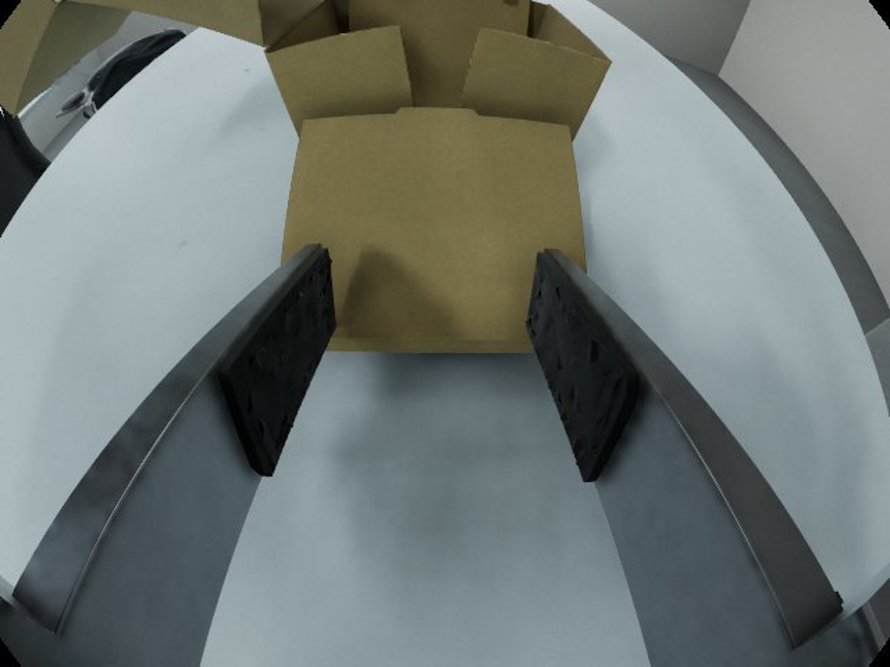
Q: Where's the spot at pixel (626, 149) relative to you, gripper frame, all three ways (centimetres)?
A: Right 12.4cm, up 3.9cm, forward 14.9cm.
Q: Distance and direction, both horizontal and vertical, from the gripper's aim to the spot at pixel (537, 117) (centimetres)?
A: Right 3.9cm, up 4.6cm.
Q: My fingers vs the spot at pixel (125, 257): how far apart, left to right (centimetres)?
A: Left 17.0cm.
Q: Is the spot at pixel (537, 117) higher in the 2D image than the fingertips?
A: Yes.
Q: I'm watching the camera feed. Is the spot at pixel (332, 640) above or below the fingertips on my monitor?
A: Below.
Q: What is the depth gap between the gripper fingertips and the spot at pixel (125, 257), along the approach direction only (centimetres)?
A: 6.6cm.
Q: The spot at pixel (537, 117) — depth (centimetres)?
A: 12.2cm.
